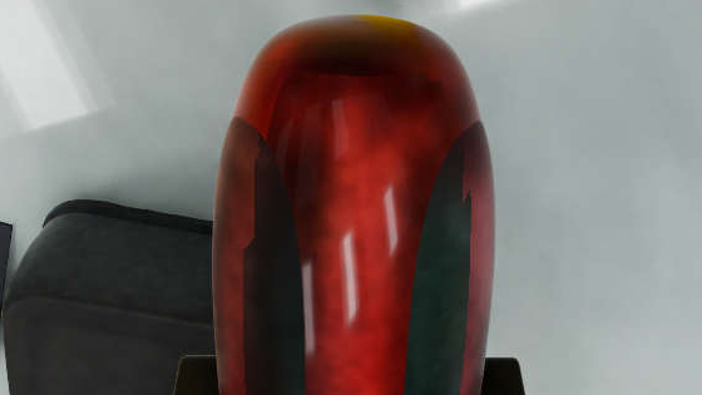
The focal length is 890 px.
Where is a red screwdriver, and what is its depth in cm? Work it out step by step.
Position in the image: (385, 233)
Opposite edges: (212, 261), (495, 261)
Span in pixels = 495 - 212 = 283 px
Physical span ≈ 3.1 cm
Distance from the camera = focal length × physical span / span in pixels = 890 × 3.1 / 283 = 9.7 cm
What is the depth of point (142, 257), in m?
0.163
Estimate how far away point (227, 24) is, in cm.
15.8
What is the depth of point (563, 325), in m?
0.183
